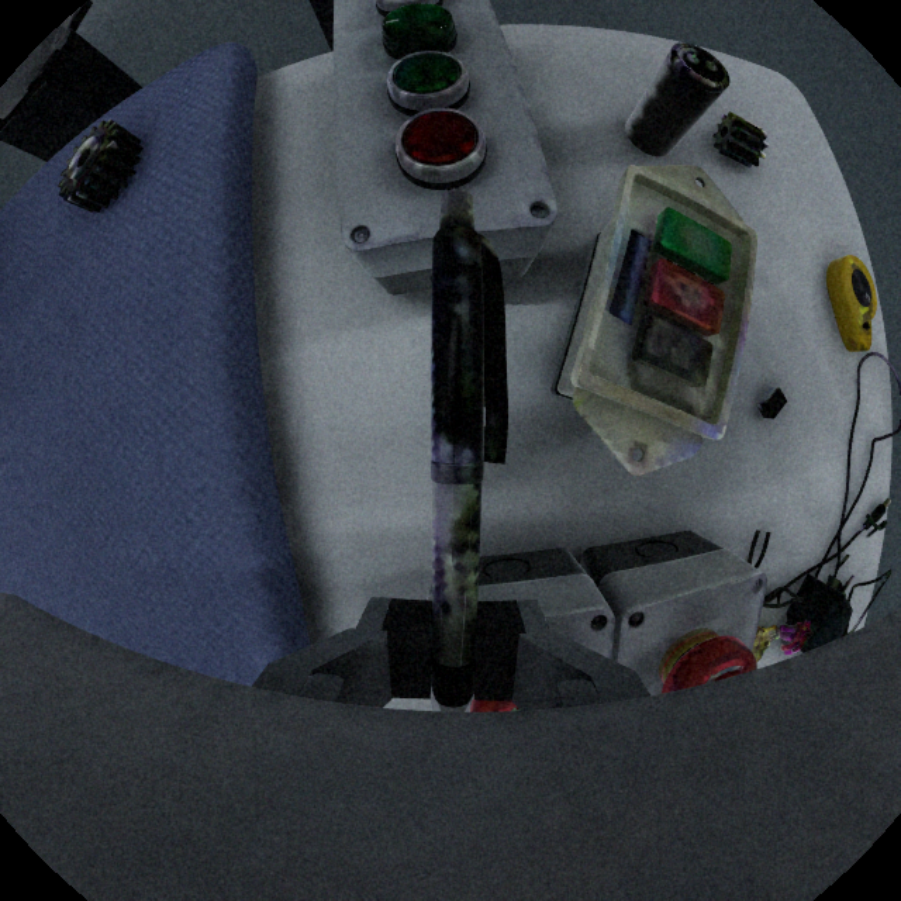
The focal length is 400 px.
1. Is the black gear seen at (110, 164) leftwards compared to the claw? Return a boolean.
True
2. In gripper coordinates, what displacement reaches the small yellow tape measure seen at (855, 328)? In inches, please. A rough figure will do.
Right 10 in, then up 4 in, then forward 3 in.
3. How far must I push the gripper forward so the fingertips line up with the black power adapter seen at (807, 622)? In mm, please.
73 mm.
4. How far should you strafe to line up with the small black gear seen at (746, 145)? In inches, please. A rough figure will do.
Right 7 in.
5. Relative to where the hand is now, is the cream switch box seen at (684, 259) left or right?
Right.
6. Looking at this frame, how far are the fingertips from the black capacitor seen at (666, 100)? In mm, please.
229 mm.
